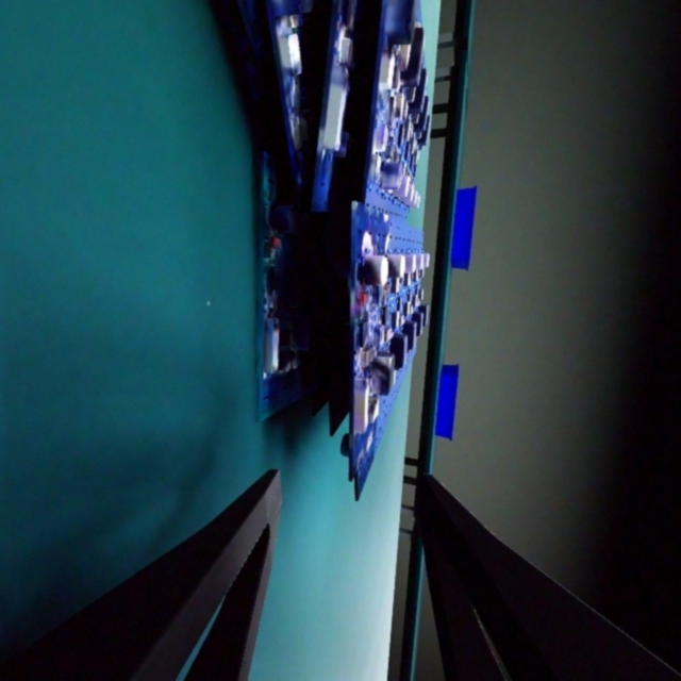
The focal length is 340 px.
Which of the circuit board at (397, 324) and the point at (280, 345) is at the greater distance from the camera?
circuit board at (397, 324)
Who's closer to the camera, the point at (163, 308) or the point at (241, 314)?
point at (163, 308)
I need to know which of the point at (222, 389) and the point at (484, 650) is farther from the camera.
point at (222, 389)
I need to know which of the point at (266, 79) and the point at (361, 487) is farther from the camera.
point at (361, 487)
